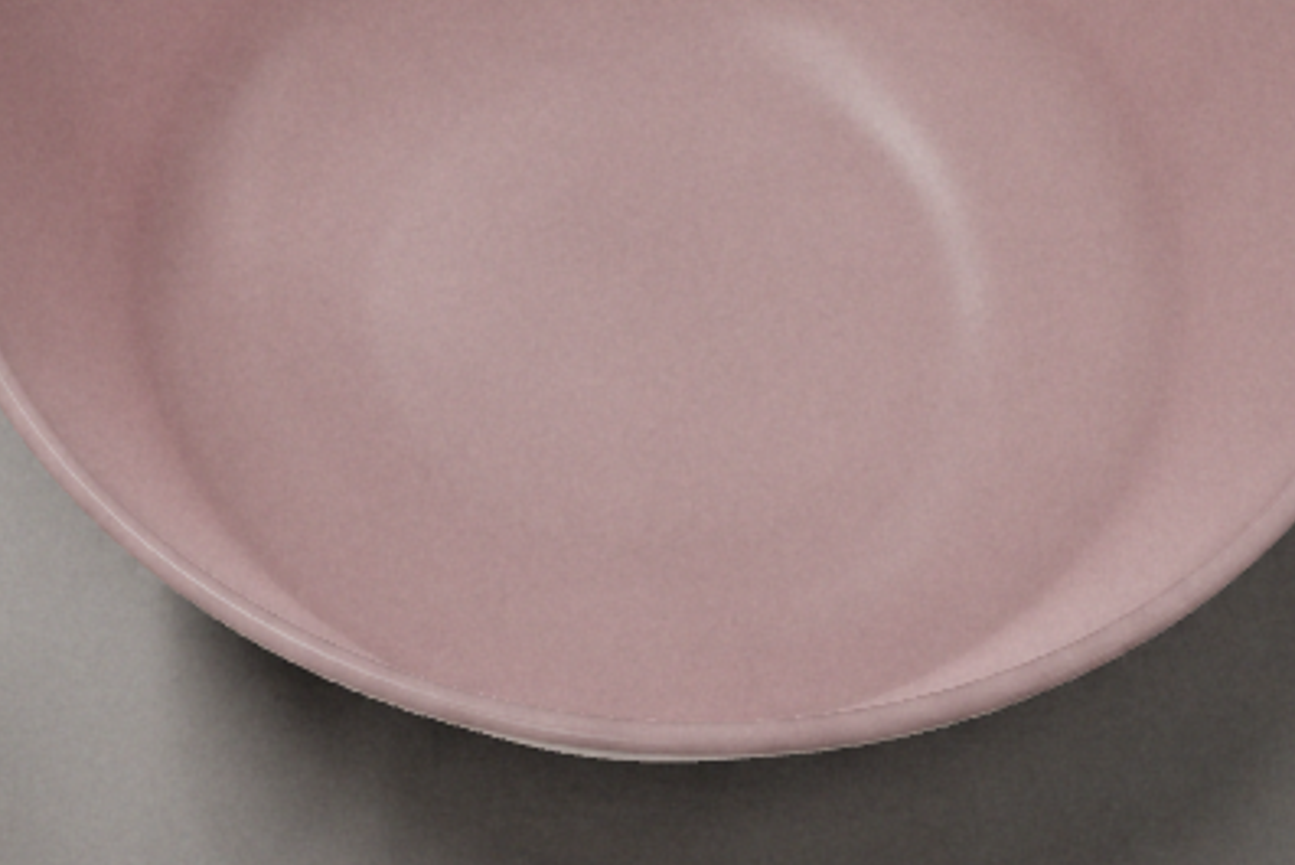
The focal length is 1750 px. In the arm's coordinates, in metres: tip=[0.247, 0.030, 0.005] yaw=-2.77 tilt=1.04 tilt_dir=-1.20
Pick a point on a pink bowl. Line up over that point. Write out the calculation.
Pink bowl: pixel (1035, 252)
Spot straight below the gripper: (718, 728)
Gap right in the picture ≈ 0.037 m
Gap up in the picture ≈ 0.055 m
Picture right, in the arm's axes = (cos(yaw), sin(yaw)) = (cos(-2.77), sin(-2.77)) = (-0.932, -0.363)
Picture up, in the arm's axes = (-sin(yaw), cos(yaw)) = (0.363, -0.932)
Move = gap right × picture right + gap up × picture up = 0.037 × (-0.932, -0.363) + 0.055 × (0.363, -0.932) = (-0.015, -0.065) m
New position = tip + move = (0.247, 0.030) + (-0.015, -0.065) = (0.232, -0.035) m
Length of the move = √((-0.015)² + (-0.065)²) = 0.067 m
Lined up before the move (within 0.02 m)? 0.067 ≥ 0.02, so no
